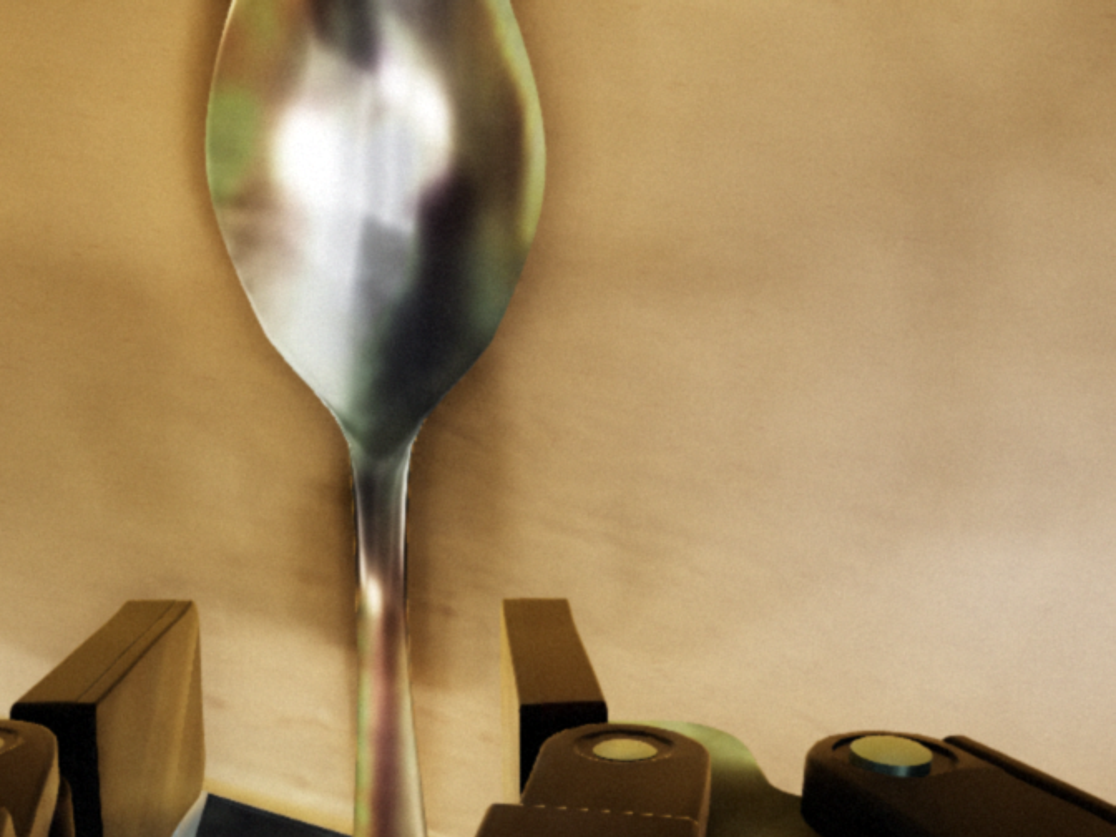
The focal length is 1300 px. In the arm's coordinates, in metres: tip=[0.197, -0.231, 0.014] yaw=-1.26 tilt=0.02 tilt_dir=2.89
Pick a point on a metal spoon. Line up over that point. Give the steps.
Metal spoon: pixel (377, 150)
Spot straight below the gripper: (365, 652)
Error right in the image ~ 0.002 m
Error up in the image ~ 0.056 m
Image right, in the arm's axes = (cos(yaw), sin(yaw)) = (cos(-1.26), sin(-1.26)) = (0.306, -0.952)
Image up, in the arm's axes = (-sin(yaw), cos(yaw)) = (0.952, 0.306)
Move = error right * image right + error up * image up = 0.002 * (0.306, -0.952) + 0.056 * (0.952, 0.306) = (0.054, 0.015) m
New position = tip + move = (0.197, -0.231) + (0.054, 0.015) = (0.251, -0.216) m
Length of the move = sqrt(0.054**2 + 0.015**2) = 0.056 m
Lined up before moving (within 0.02 m)? 0.056 >= 0.02, so no
